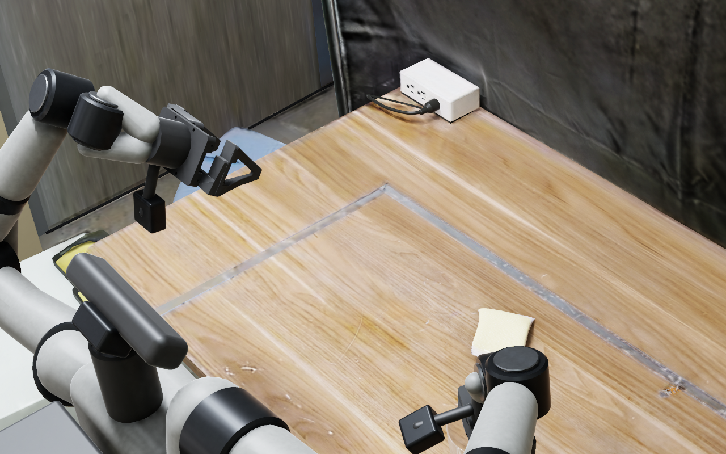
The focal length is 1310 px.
real distance the white power box at column 446, row 91 to the spot at column 598, row 239	0.43 metres
nearest to cam (the white power box at column 446, row 91|the spot at column 439, row 301)	the spot at column 439, row 301
measured depth of the spot at column 33, row 343	1.61 metres
the spot at column 343, row 61 depth (from camera)	2.53 metres
Euclidean distance the spot at column 439, row 301 to the spot at column 547, row 306	0.16 metres
depth diff the spot at column 547, row 306 - the spot at column 79, row 394	0.53 metres
depth at the spot at column 598, row 239	2.03 metres
